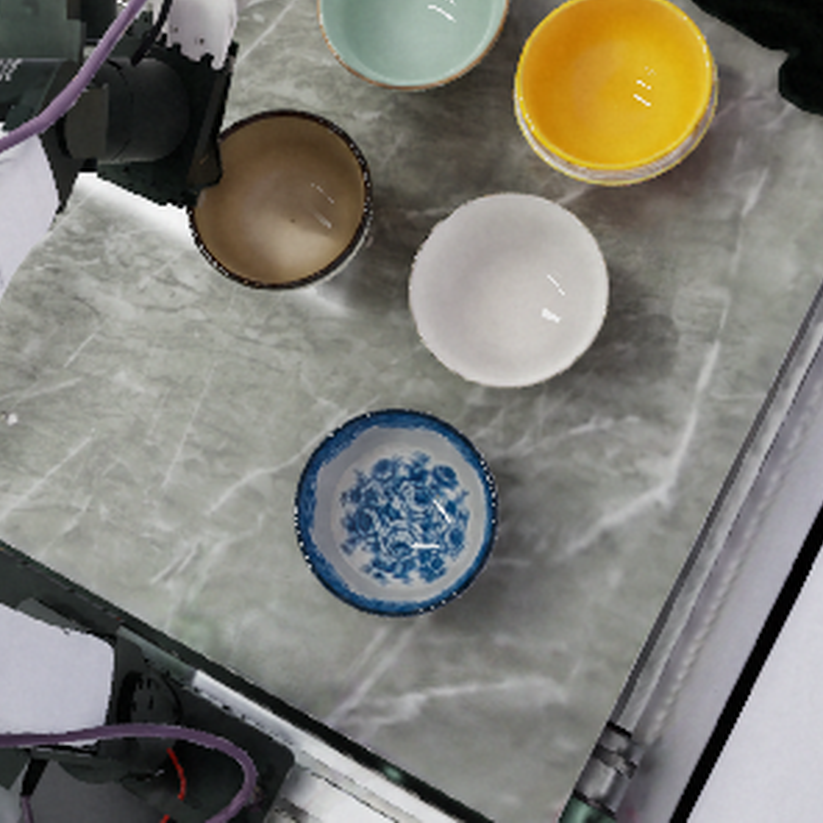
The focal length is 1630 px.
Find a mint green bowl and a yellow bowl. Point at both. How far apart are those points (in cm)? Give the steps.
Mint green bowl: pixel (410, 12), depth ~ 105.5 cm
Yellow bowl: pixel (626, 70), depth ~ 99.4 cm
Offset across the image ~ 13.4 cm
Depth offset = 105.5 - 99.4 = 6.1 cm
Total distance = sqrt(offset across the image**2 + depth offset**2) = sqrt(13.4**2 + 6.1**2) = 14.7 cm
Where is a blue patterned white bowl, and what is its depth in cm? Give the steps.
Position in the image: (421, 482)
Edges: (397, 409), (397, 616)
Size in the image = 616 - 409 = 207 px
Physical size ~ 11.9 cm
Depth = focal length * physical size / size in the image = 1630 * 11.9 / 207 = 93.7 cm
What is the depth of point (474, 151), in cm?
103.7
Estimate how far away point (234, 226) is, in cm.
102.6
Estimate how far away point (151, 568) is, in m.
1.035
